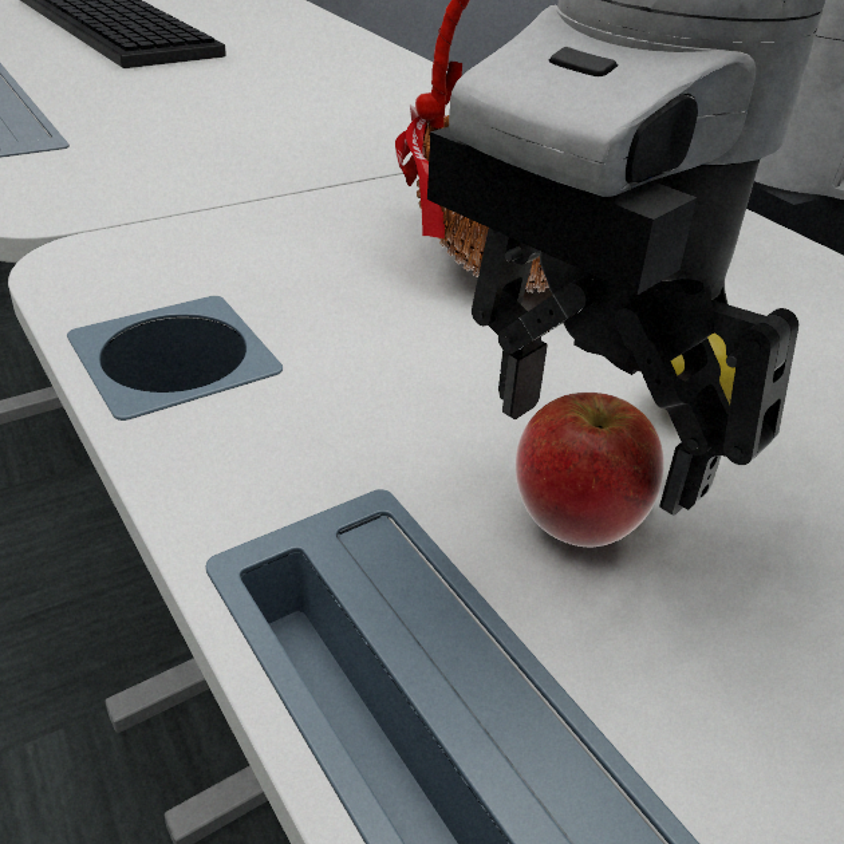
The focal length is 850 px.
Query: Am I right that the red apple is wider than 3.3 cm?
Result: yes
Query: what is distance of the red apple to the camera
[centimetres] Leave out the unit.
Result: 37.3
